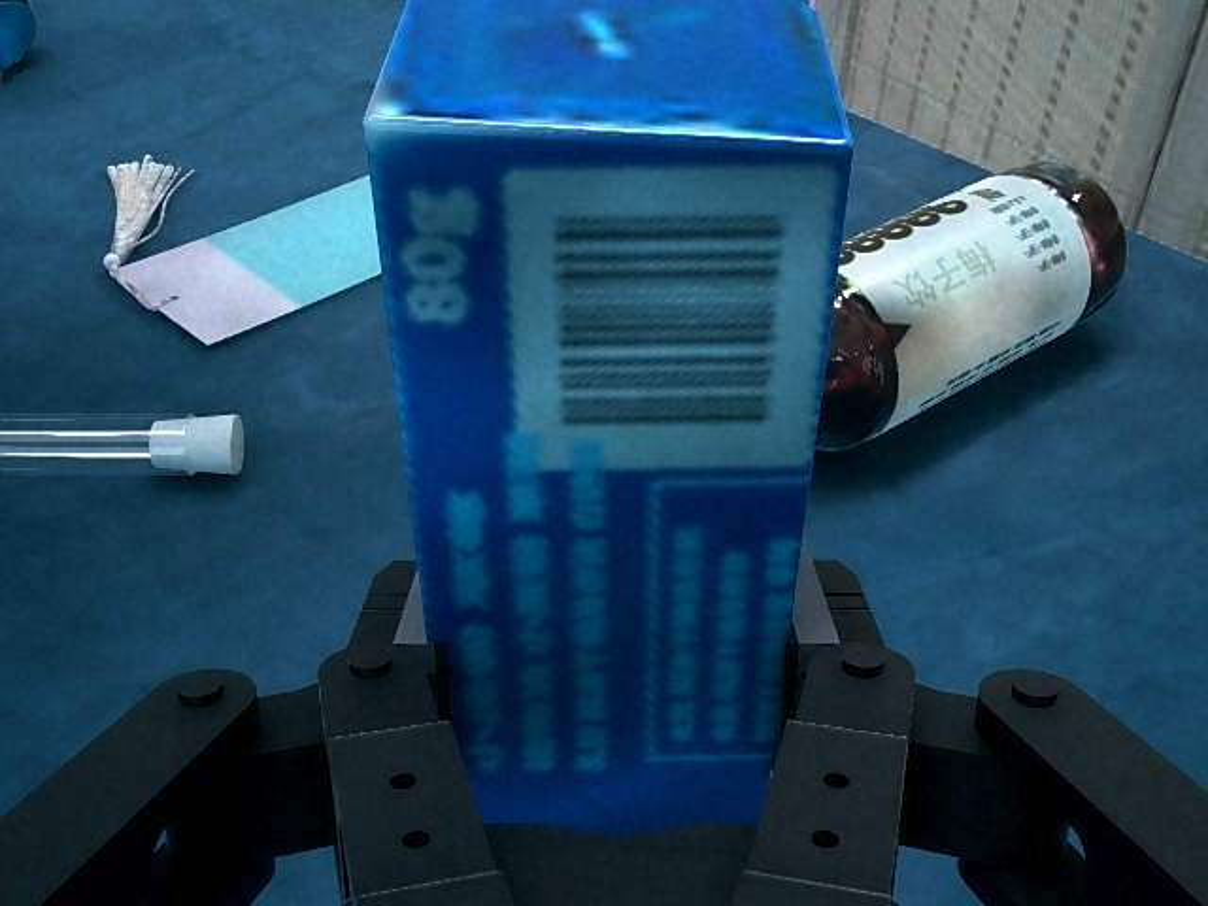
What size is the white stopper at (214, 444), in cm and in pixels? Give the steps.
True size ≈ 1.9 cm
Edge pixels: (184, 444), (243, 444)
Size in pixels = 243 - 184 = 59 px
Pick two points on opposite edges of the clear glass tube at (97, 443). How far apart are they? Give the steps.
True size ≈ 2.0 cm
Edge pixels: (97, 413), (97, 473)
Size in pixels = 473 - 413 = 60 px
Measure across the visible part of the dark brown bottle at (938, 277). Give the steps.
True size ≈ 6.2 cm
Edge pixels: (904, 215), (990, 371)
Size in pixels = sqrt((990 - 904)^2 + (371 - 215)^2) = 178 px
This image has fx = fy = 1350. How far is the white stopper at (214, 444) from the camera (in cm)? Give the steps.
Distance from the camera = focal length * true size / size in pixels = 1350 * 1.9 / 59 = 43.5 cm
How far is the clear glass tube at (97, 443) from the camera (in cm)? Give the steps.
Distance from the camera = focal length * true size / size in pixels = 1350 * 2.0 / 60 = 45.0 cm
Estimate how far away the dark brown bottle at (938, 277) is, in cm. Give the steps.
Distance from the camera = focal length * true size / size in pixels = 1350 * 6.2 / 178 = 47.0 cm
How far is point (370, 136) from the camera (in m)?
0.127
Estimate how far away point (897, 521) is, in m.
0.444
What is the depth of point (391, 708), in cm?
14.8
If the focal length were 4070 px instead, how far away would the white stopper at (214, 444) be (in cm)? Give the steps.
Distance from the camera = focal length * true size / size in pixels = 4070 * 1.9 / 59 = 131.1 cm
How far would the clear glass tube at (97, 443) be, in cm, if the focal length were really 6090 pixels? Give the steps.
Distance from the camera = focal length * true size / size in pixels = 6090 * 2.0 / 60 = 203.0 cm
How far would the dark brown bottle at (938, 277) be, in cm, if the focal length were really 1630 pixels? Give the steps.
Distance from the camera = focal length * true size / size in pixels = 1630 * 6.2 / 178 = 56.8 cm
